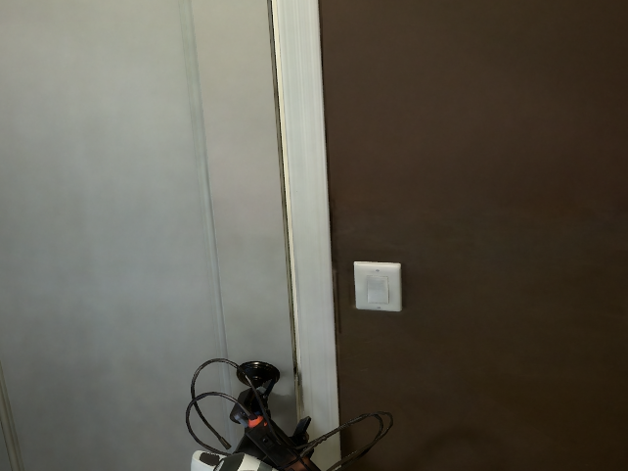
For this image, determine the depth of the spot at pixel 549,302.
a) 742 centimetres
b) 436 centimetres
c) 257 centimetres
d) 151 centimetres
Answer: b
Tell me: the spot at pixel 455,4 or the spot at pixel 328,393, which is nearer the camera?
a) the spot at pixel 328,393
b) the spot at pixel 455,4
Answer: b
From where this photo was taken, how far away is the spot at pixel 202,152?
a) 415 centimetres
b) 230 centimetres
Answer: a
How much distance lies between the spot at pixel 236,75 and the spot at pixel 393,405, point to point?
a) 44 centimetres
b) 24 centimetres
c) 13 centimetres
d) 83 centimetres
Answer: d
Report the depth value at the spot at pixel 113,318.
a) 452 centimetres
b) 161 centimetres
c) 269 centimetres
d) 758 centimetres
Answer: a
